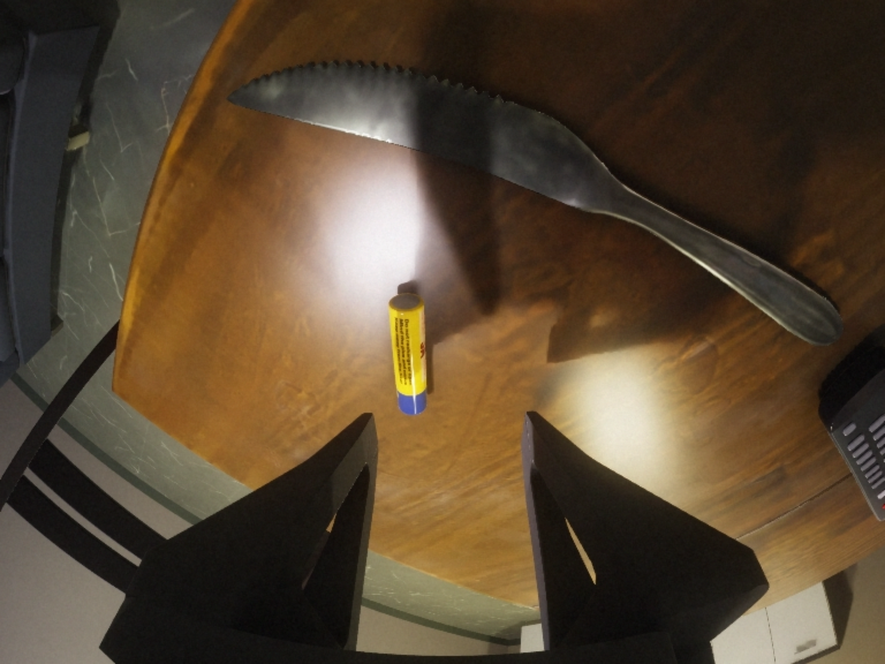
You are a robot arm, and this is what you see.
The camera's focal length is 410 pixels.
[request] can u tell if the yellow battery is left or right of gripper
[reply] left
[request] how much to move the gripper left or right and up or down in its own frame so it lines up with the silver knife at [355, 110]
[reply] left: 0.9 in, up: 3.3 in
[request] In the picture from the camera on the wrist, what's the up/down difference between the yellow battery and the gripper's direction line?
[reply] up: 0.8 in
